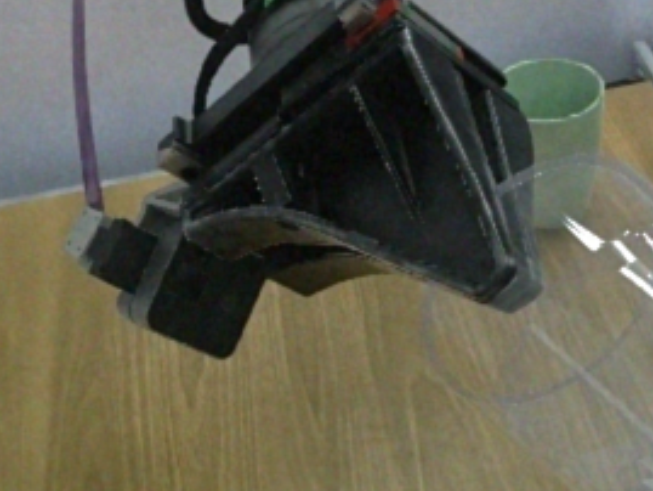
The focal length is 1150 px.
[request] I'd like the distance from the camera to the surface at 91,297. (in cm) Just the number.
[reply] 85.1
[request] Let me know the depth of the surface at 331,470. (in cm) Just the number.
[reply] 69.5
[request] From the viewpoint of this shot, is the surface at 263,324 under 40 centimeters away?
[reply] No
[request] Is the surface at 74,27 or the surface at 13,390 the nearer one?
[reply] surface at 74,27
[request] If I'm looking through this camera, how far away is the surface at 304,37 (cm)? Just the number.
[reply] 34.3
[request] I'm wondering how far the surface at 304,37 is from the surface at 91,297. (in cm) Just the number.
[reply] 54.4
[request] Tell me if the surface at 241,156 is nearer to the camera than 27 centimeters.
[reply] No
